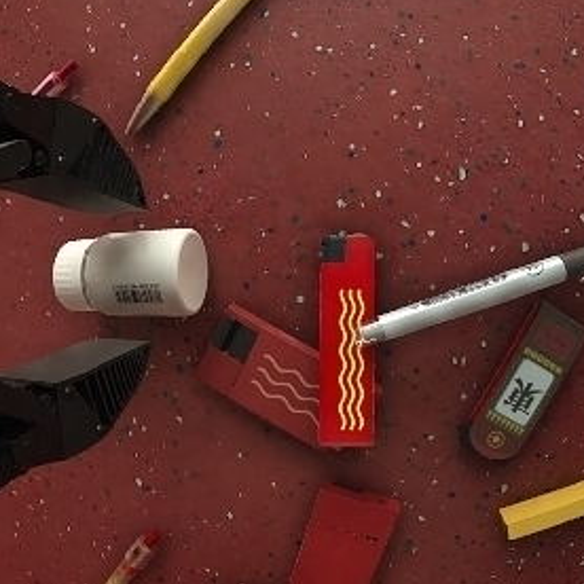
[request] distance camera the flat red box at (316, 582)
1) 0.11 metres
2) 0.19 metres
[reply] 2
[request] Say whether the spot at pixel (305, 477) is located less than 0.1 metres from the camera that shot this.
1) Yes
2) No
[reply] 2
[request] Is it more than 0.07 metres from the camera to the flat patterned box at (500, 417)?
1) No
2) Yes
[reply] 2
[request] Quick one: depth of the long yellow case at (536, 513)?
1) 0.17 metres
2) 0.08 metres
[reply] 1
